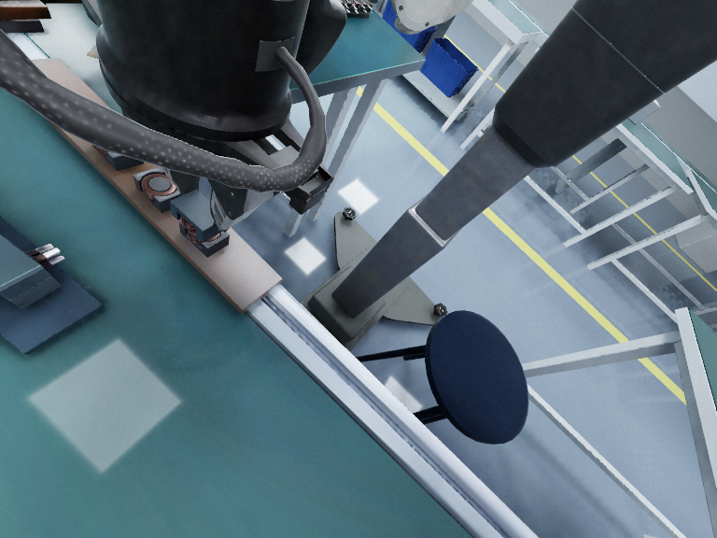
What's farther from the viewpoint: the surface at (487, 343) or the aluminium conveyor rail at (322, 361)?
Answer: The surface at (487, 343).
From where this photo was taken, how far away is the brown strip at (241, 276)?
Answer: 24.5 cm.
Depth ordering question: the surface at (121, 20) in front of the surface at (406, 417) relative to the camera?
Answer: Yes.
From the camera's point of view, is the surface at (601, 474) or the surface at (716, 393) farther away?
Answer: The surface at (601, 474).
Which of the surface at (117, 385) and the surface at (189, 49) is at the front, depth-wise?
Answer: The surface at (189, 49).
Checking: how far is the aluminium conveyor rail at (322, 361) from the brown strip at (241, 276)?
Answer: 10.5 cm.
